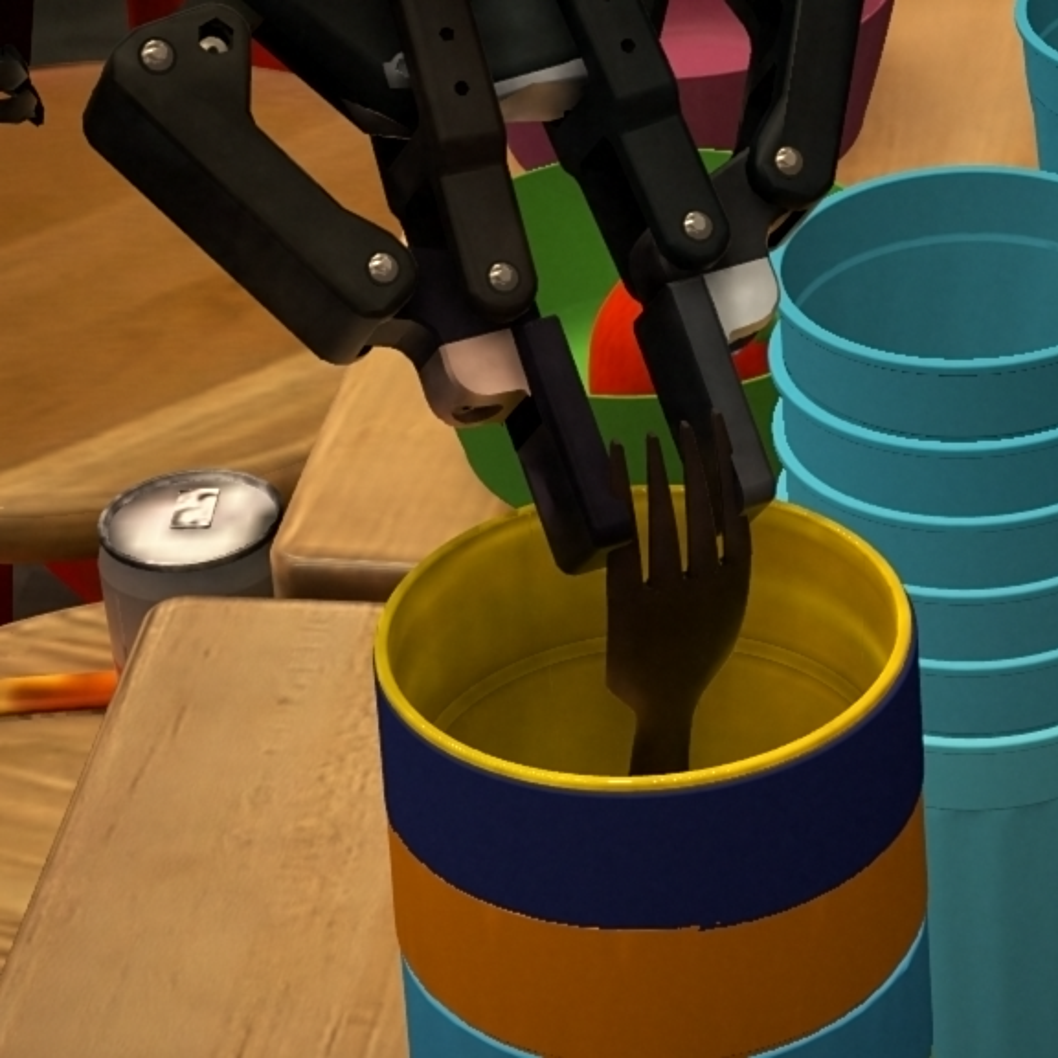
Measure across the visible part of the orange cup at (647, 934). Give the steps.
Actual span: about 8.5 cm
Opposite edges: (400, 947), (923, 920)
Apparent span = sqrt((923 - 400)^2 + (947 - 920)^2) = 524 px
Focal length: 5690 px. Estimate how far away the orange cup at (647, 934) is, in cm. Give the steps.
Depth = focal length * actual span / apparent span = 5690 * 8.5 / 524 = 92.3 cm
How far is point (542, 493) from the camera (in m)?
0.894
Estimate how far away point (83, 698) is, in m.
1.854
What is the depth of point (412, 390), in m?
1.430
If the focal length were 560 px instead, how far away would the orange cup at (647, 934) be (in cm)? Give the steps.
Depth = focal length * actual span / apparent span = 560 * 8.5 / 524 = 9.1 cm
